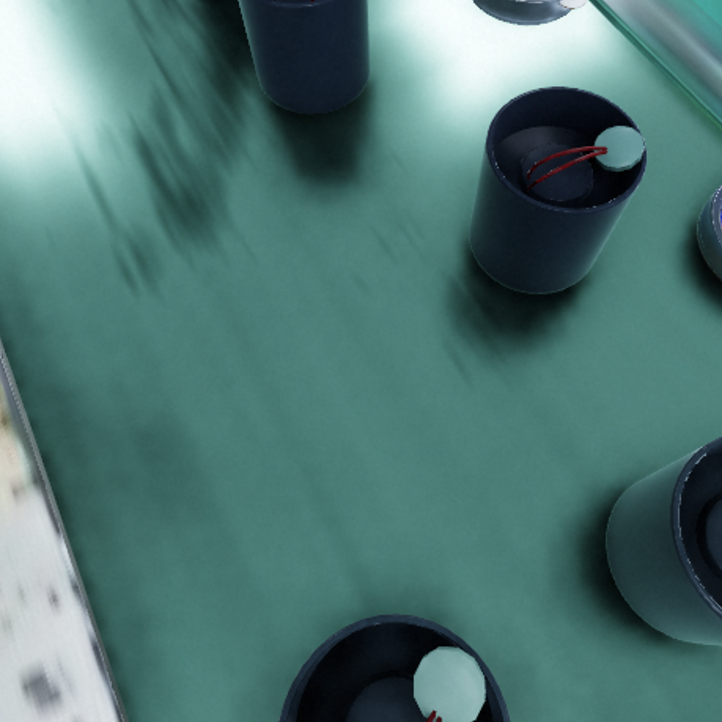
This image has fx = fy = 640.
Work out how far the point at column 296, row 499 is from the camera's viewpoint. Tell me briefly. The point at column 296, row 499 lies at roughly 10.6 inches from the camera.
Work out how far the point at column 192, row 208 is from the camera's viewpoint. Tell me briefly. The point at column 192, row 208 lies at roughly 12.7 inches from the camera.
Work out how far the point at column 257, row 653 is from the camera's viewpoint. Tell me briefly. The point at column 257, row 653 lies at roughly 9.8 inches from the camera.
